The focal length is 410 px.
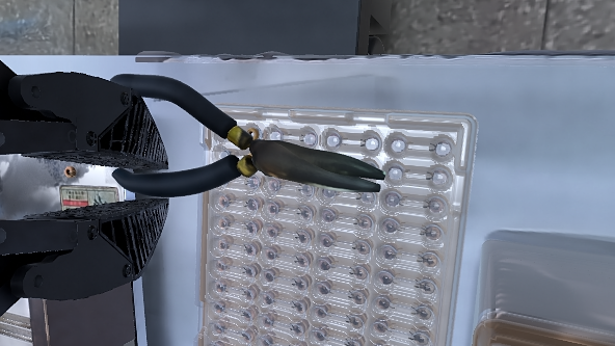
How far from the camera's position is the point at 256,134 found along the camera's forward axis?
11.97 inches

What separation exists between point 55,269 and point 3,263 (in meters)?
0.012

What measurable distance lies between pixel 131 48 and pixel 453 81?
34.00 inches

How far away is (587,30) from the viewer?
837 millimetres

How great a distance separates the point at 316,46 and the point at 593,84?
57.2cm

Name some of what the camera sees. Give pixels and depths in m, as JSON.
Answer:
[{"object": "pliers", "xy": [278, 166], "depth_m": 0.167}]

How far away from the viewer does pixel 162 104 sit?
363 mm

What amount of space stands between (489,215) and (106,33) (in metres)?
1.419

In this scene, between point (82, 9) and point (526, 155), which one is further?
point (82, 9)

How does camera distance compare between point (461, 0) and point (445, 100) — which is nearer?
point (445, 100)

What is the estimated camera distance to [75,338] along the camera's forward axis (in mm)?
286

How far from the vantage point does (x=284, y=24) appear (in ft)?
2.568

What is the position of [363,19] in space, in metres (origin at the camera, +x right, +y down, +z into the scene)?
(0.099, -0.276, 0.746)

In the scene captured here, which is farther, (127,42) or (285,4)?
(127,42)

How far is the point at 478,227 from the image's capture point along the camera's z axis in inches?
10.56

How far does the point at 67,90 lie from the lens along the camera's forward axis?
115 millimetres

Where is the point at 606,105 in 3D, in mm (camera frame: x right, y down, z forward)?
(168, -38, 237)

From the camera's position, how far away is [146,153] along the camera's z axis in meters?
0.162
